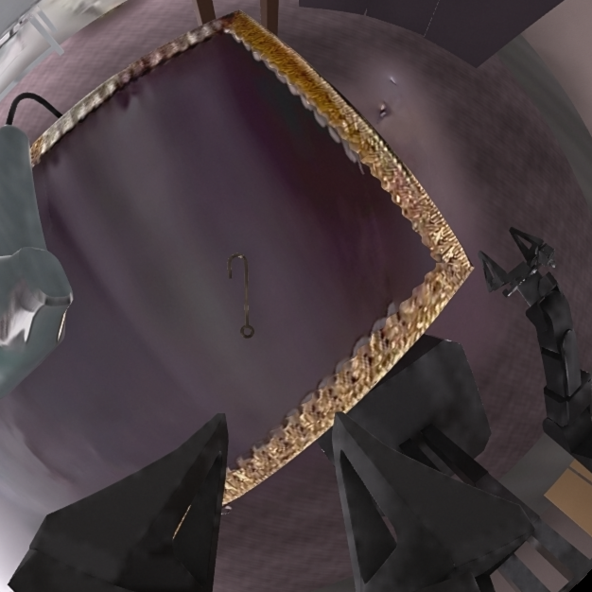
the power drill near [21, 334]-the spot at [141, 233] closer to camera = The power drill near [21, 334]
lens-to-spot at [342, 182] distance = 171mm
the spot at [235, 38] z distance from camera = 160mm
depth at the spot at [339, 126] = 168mm
